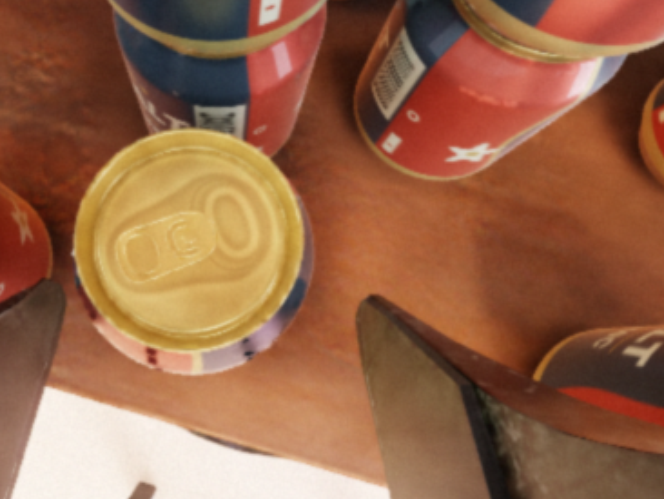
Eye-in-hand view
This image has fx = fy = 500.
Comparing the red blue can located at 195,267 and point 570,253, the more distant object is point 570,253.
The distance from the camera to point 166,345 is 106 millimetres.
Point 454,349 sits 110 millimetres from the camera.
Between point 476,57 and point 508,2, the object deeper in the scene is point 476,57.
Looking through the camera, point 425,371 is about 107 millimetres away.
